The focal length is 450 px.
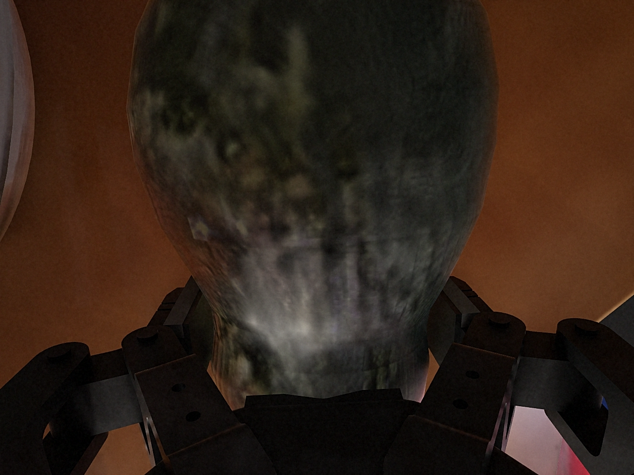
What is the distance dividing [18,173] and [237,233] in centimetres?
8.9

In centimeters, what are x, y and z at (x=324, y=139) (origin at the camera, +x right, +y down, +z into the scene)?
(0.1, -1.7, 7.7)

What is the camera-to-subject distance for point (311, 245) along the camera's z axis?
8.6 cm

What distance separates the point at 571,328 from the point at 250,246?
7.7 cm

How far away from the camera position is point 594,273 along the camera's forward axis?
18.7cm

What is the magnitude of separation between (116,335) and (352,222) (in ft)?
0.45

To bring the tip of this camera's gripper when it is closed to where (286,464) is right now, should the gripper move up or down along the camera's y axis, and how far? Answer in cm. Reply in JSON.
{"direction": "down", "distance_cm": 1.8}

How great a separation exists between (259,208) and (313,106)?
2.1 centimetres

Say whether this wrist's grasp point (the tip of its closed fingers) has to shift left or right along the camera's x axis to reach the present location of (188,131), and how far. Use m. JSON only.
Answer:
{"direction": "left", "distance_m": 0.024}

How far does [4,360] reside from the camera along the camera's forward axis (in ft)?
0.59

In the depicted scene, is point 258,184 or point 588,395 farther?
point 588,395

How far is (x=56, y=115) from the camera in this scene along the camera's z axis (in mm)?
173

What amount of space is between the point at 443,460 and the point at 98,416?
81mm

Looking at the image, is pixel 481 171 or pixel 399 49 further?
pixel 481 171

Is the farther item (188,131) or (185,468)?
(188,131)

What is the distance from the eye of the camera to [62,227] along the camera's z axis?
0.18 metres

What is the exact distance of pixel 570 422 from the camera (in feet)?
0.34

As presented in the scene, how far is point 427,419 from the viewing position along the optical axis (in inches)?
2.85

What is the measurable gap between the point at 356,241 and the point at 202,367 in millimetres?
39

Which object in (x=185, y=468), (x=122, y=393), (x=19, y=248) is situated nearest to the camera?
(x=185, y=468)

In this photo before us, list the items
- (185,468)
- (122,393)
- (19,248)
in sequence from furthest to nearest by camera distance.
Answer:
1. (19,248)
2. (122,393)
3. (185,468)

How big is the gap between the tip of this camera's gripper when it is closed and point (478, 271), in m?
0.07

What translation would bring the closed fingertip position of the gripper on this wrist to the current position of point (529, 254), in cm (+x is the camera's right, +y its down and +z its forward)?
(8.7, -1.2, 2.9)

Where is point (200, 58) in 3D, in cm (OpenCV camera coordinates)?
(-2.1, -3.2, 8.0)

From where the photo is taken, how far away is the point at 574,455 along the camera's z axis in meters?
1.04

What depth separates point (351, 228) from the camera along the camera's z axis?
8.5 centimetres

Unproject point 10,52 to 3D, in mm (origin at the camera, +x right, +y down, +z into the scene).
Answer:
(-66, -40, 97)
